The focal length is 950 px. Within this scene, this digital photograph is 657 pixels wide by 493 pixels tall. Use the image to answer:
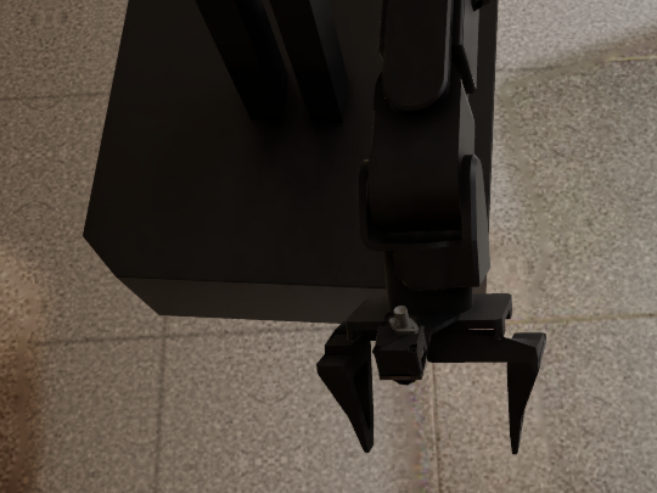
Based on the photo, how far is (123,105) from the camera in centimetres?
154.0

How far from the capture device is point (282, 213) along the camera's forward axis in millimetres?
1439

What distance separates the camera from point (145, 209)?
4.830 ft

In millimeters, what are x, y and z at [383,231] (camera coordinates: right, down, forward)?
(36, -10, 618)

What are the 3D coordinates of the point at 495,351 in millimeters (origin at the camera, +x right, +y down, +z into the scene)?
(105, 65, 591)

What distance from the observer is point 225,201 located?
145.9 cm

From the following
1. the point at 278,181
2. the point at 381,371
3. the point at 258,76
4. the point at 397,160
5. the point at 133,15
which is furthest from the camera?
the point at 133,15

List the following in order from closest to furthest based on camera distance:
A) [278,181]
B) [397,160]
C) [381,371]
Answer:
[381,371] < [397,160] < [278,181]

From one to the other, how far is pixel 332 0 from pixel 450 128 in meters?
1.02

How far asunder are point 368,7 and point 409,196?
1.02 metres

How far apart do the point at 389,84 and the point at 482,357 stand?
18.2 cm

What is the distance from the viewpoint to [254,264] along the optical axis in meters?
1.42

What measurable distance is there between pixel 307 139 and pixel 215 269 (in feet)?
0.80

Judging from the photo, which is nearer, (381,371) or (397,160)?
(381,371)

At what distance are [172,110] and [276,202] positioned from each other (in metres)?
0.23

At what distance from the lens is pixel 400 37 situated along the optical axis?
614 mm

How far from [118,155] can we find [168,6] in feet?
0.89

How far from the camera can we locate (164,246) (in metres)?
1.45

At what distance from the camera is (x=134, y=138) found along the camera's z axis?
151.7cm

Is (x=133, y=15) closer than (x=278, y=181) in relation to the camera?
No

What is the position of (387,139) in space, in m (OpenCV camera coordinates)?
(0.038, -0.068, 0.603)

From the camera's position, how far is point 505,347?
0.59 meters

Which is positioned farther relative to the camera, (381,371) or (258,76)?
(258,76)
